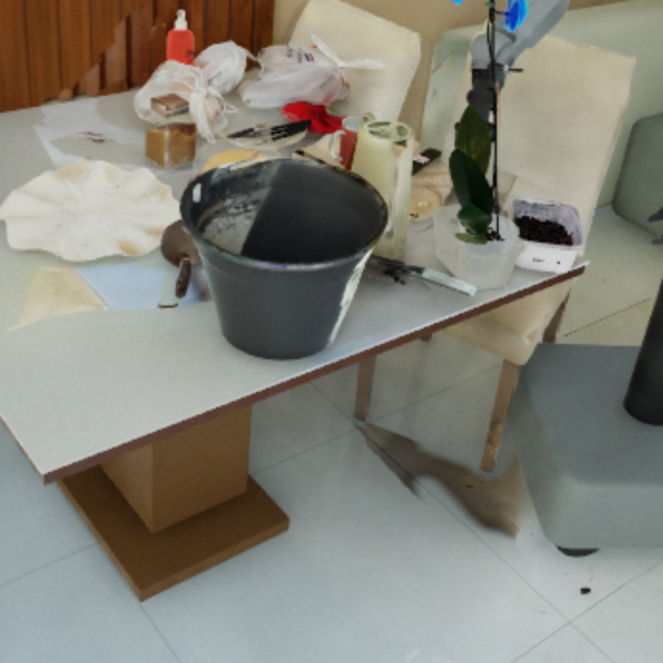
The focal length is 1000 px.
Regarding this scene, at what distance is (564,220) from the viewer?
6.914 feet

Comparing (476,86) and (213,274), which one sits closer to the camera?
(213,274)

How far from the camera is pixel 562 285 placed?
8.583 feet

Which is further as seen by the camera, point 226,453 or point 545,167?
point 545,167

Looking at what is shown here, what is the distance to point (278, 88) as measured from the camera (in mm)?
2465

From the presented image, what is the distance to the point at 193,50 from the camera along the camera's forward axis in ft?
8.53

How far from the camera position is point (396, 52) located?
99.57 inches

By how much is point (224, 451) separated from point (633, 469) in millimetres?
954

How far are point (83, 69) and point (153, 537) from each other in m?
1.14

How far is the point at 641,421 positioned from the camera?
8.180 feet

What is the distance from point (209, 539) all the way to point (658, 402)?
112.6 centimetres

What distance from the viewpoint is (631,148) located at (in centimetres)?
373.9

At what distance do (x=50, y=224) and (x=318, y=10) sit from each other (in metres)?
1.14

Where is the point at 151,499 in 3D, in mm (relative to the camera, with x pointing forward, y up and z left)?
(2299, -378, 405)

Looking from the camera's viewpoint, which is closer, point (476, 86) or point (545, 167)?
point (476, 86)

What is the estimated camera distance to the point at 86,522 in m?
2.40

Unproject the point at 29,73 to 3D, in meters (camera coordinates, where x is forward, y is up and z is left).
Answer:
(2.361, 0.611, 0.715)
